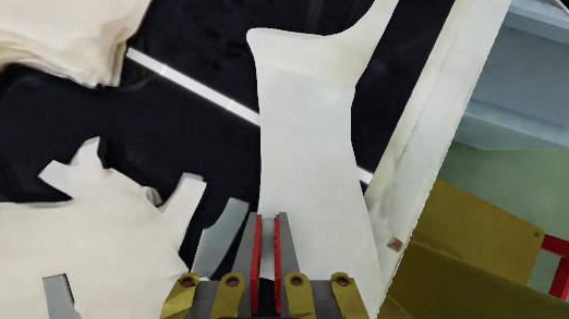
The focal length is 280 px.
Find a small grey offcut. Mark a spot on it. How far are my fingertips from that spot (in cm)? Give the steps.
Where the fingertips would meet: pixel (268, 230), depth ≈ 18.3 cm
Small grey offcut: pixel (60, 294), depth ≈ 19.8 cm
Forward = object depth − fingertip depth = 19.8 − 18.3 = 1.5 cm
Right of the fingertips ≈ -14.7 cm
Down from the fingertips ≈ 5.0 cm
Distance = √(forward² + right² + down²) = √(1.5² + (-14.7)² + 5.0²) = 15.6 cm
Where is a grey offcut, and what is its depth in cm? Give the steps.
Pixel: (206, 258)
Opposite edges: (205, 227), (233, 242)
Span in pixels = √((233 − 205)² + (242 − 227)²) = 32 px
Actual span ≈ 2.5 cm
Depth = focal length × actual span / span in pixels = 280 × 2.5 / 32 = 21.9 cm
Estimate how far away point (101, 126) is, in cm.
23.7
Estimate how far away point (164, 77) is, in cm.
24.3
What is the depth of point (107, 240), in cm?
20.3
